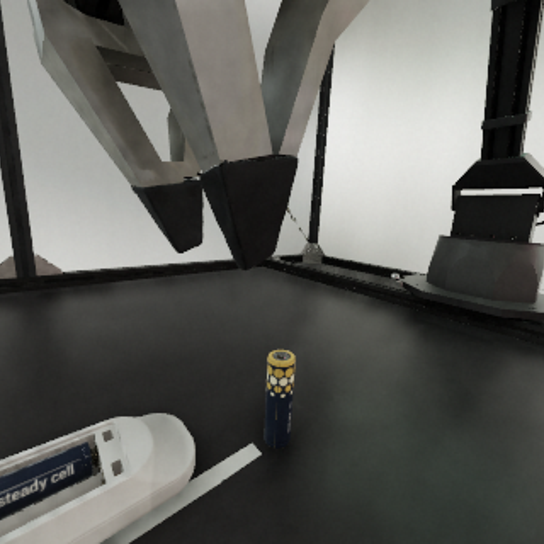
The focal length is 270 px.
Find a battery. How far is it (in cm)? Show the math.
Pixel: (277, 376)
Edges: (277, 448), (281, 350)
Size in the image = sqrt((281 - 277)^2 + (448 - 350)^2) = 98 px
Real size ≈ 5.2 cm
Depth = focal length * real size / size in the image = 270 * 5.2 / 98 = 14.3 cm
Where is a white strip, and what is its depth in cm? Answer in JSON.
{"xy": [201, 488], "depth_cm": 12.1}
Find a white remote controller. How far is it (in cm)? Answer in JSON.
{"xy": [130, 481], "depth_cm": 10.4}
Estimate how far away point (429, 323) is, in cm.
33.5
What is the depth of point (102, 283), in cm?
42.9
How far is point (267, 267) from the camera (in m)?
0.622
